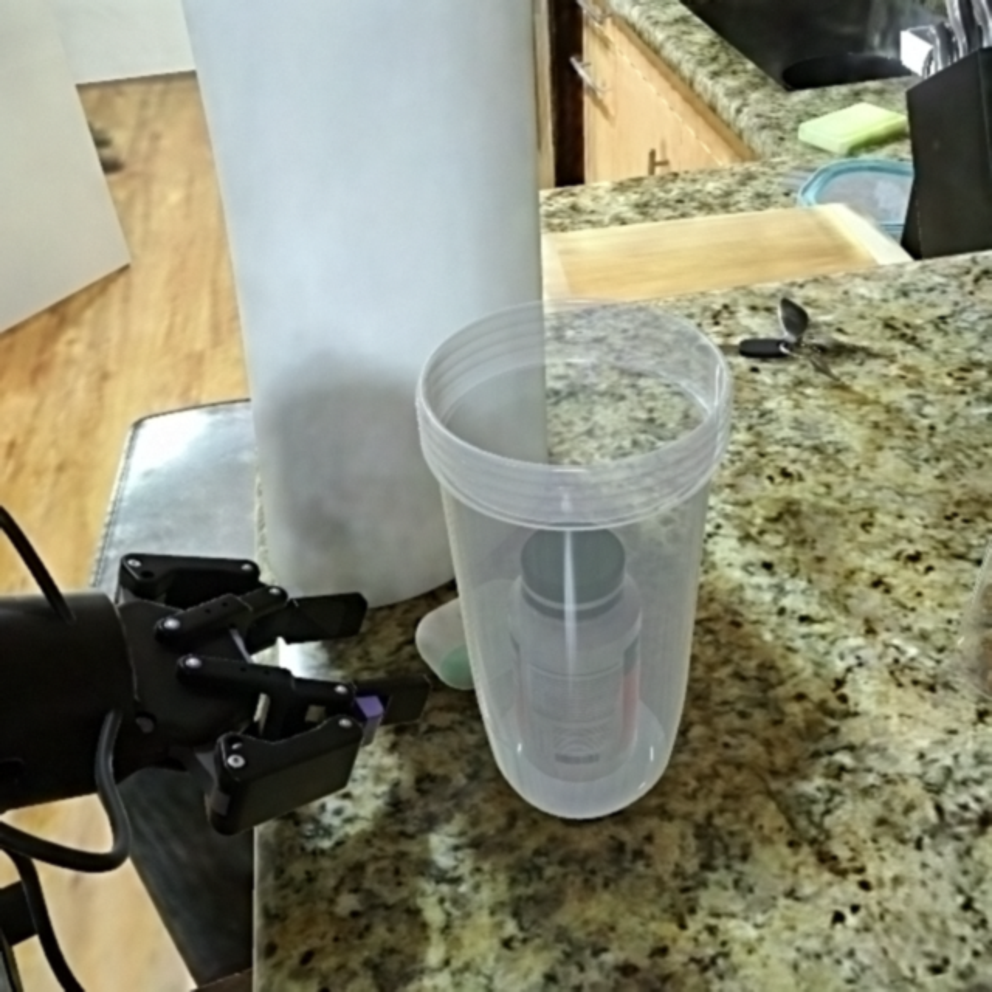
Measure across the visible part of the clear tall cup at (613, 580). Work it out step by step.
Physical span ~ 18.8 cm
Endpoints: (552, 299), (657, 779)
Span in the image = sqrt((657 - 552)**2 + (779 - 299)**2) = 491 px
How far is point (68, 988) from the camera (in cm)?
30.2
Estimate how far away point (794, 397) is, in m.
0.633
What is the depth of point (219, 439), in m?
1.175
